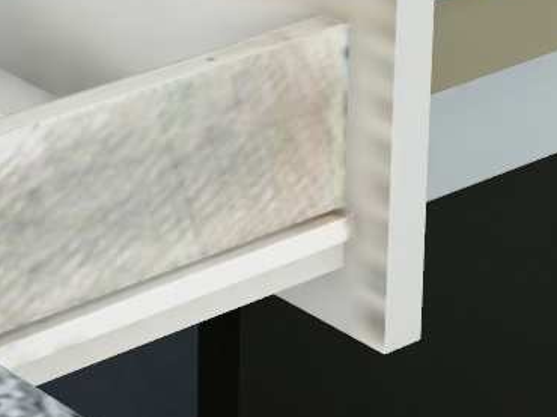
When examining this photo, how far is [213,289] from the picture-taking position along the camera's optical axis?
3.375 ft

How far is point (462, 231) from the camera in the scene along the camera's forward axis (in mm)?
2049

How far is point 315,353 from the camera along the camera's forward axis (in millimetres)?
1990

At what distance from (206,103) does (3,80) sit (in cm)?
21.9

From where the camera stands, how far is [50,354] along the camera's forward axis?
1.00 meters

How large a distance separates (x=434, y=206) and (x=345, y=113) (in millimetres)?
970

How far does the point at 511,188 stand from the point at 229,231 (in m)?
1.05

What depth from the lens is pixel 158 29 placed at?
1126 mm

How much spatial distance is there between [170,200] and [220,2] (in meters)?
0.11

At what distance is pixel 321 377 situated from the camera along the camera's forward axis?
200.2 cm

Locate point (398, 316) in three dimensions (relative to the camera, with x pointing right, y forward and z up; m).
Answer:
(0.043, 1.075, -0.039)

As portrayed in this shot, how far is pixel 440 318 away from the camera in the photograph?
206.5 centimetres

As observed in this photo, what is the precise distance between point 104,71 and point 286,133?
0.14 meters

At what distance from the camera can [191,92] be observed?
1.00 meters

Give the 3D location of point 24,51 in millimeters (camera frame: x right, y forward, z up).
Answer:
(-102, 1200, 63)

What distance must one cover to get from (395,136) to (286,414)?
966 mm

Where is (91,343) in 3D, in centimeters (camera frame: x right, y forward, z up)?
(-6.3, 100.9, -4.6)

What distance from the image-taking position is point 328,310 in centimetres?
109.5
